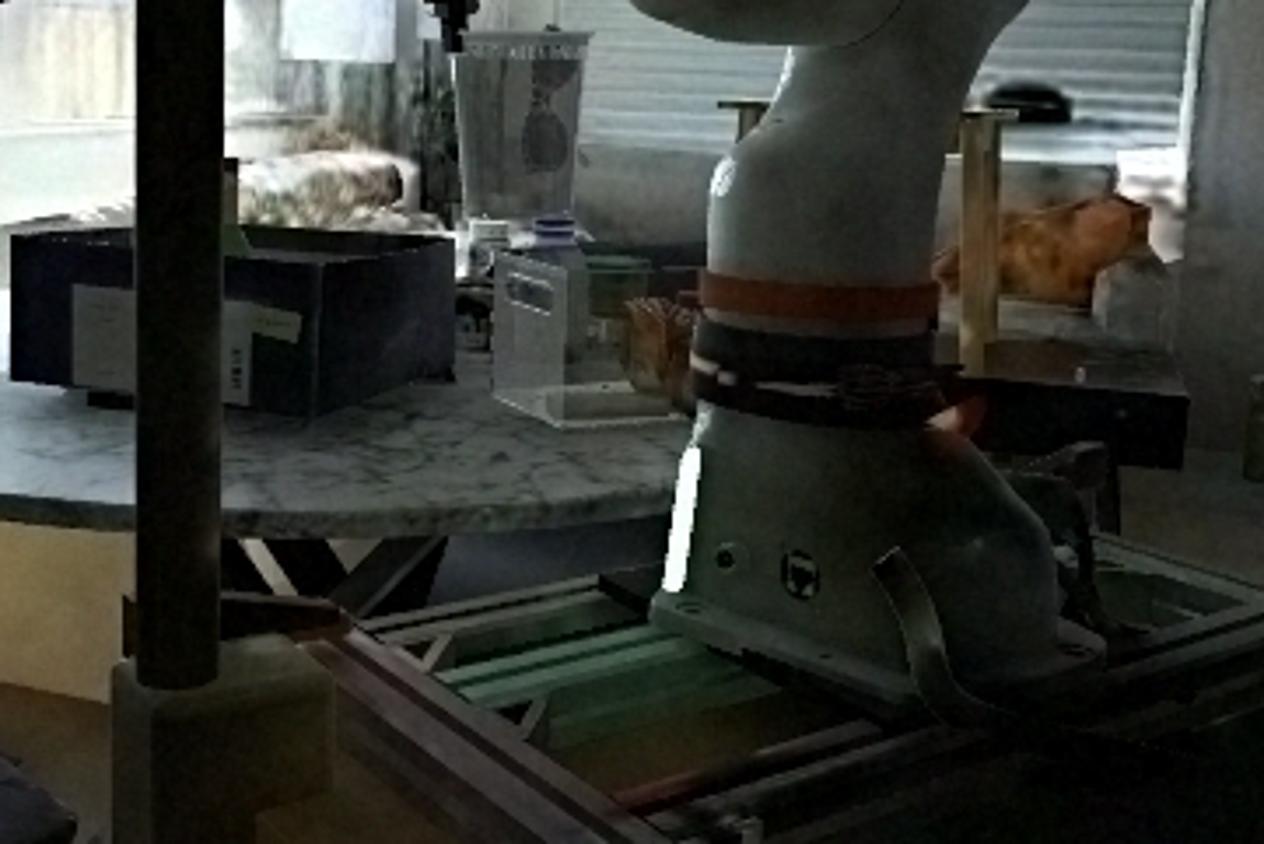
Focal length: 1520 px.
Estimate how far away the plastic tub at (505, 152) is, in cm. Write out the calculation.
Actual span ≈ 13.9 cm
Edge pixels: (521, 31), (521, 219)
Span in the image = 219 - 31 = 188 px
Depth = focal length × actual span / span in the image = 1520 × 13.9 / 188 = 112.4 cm
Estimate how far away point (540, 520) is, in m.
0.984
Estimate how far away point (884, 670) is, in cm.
66.3
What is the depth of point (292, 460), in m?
1.062
